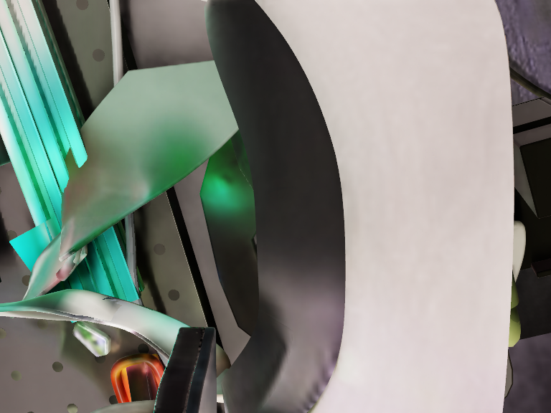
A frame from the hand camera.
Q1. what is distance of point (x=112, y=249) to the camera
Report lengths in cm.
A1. 37.8 cm

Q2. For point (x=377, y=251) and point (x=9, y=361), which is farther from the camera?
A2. point (x=9, y=361)

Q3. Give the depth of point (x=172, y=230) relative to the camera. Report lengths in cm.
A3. 39.9 cm

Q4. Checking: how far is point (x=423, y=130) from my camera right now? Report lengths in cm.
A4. 19.9 cm

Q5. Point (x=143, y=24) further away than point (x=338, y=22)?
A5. yep

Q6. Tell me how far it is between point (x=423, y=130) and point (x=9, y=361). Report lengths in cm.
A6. 31.3 cm

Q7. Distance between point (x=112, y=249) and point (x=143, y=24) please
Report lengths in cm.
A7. 11.3 cm

